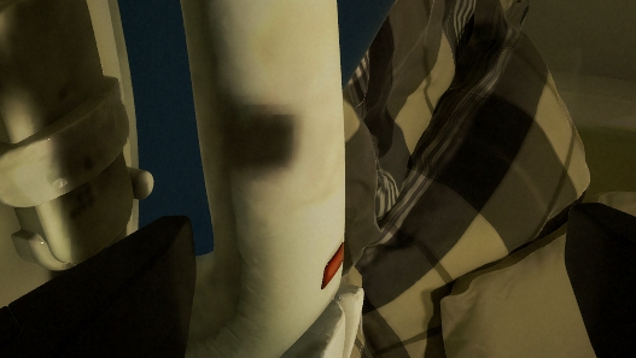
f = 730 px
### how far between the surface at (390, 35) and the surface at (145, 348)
around 583 millimeters

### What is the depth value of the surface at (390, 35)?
around 644 millimeters

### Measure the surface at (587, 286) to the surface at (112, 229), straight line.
around 132 millimeters

